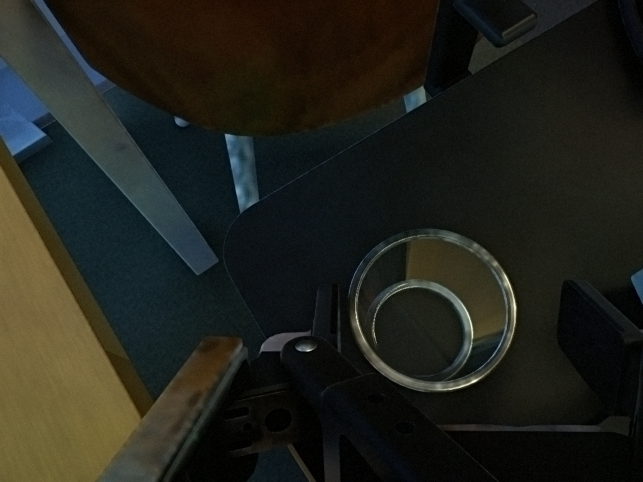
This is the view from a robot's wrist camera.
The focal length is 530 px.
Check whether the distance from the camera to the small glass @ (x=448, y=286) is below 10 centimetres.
No.
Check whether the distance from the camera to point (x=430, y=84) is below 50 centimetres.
Yes.
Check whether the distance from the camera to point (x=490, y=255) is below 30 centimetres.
Yes.
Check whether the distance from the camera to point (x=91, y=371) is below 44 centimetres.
Yes.
